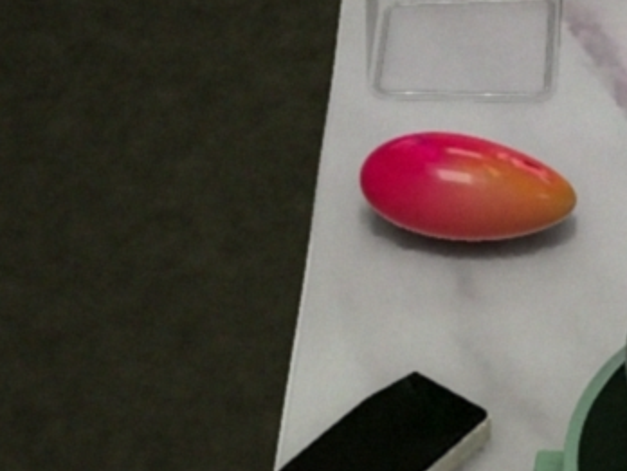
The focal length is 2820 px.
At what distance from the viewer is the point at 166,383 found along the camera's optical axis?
100.69 inches

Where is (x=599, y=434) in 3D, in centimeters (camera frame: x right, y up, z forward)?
(14.2, -9.9, 140.1)

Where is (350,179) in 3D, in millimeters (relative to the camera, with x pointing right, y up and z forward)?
(22, 33, 1654)

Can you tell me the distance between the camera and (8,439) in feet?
8.253

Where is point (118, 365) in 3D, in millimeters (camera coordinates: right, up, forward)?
(-178, -118, 2578)

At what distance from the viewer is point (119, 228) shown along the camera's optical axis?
2.718m

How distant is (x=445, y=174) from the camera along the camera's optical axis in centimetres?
157.5

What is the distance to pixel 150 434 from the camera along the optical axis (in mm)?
2511

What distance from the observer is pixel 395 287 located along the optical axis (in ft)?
5.195

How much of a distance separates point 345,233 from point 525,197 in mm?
112

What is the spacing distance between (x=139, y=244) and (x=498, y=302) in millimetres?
1161

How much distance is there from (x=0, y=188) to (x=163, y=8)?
316mm

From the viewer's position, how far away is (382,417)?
1.480 meters

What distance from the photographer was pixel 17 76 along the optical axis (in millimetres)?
2899

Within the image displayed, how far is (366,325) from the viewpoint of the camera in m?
1.562

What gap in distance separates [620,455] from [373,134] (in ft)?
1.177

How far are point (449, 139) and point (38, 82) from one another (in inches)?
53.16
